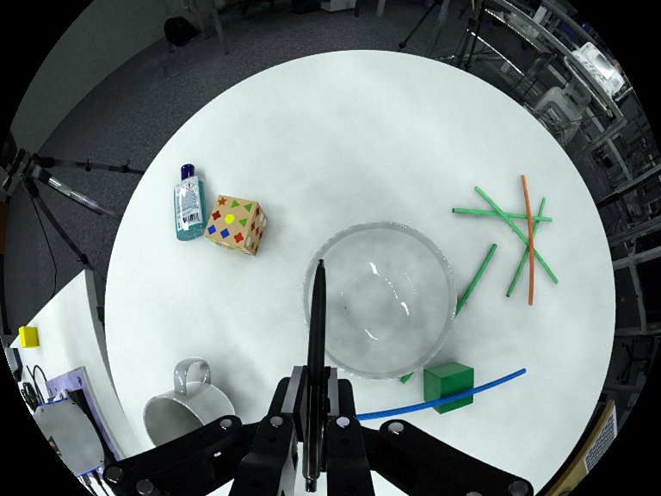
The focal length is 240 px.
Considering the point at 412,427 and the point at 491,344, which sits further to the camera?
the point at 491,344

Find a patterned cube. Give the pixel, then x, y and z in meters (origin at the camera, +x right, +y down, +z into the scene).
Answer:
(247, 224), at (-0.091, -0.026, 0.248)

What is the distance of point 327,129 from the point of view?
34.8 centimetres

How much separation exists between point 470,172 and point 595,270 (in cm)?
45.2

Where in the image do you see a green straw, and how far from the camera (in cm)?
(492, 202), 30.7 cm

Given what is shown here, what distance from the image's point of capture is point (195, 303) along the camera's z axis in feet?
0.901

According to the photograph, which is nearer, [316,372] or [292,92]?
[316,372]

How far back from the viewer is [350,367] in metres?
0.197

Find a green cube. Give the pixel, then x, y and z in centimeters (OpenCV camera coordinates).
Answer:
(454, 383), at (14.2, 15.6, 21.5)

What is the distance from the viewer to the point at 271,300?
281mm

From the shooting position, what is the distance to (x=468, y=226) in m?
0.317

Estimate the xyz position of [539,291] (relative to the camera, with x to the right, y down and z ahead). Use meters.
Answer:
(0.367, 0.076, 0.296)

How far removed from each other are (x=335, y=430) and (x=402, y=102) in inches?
18.88

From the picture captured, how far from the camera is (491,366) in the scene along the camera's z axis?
266 mm

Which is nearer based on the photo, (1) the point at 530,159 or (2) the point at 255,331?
(2) the point at 255,331

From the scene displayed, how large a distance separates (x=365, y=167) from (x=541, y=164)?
447 mm

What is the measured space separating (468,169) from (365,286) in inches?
10.82

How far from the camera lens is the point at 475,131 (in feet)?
1.214

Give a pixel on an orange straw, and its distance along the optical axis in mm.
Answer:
(530, 269), 281 mm

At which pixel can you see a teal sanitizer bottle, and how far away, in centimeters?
(191, 218), 26.9 centimeters

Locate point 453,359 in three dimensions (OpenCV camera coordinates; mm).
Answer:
(168, 153, 269)

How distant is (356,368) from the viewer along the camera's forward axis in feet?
0.661
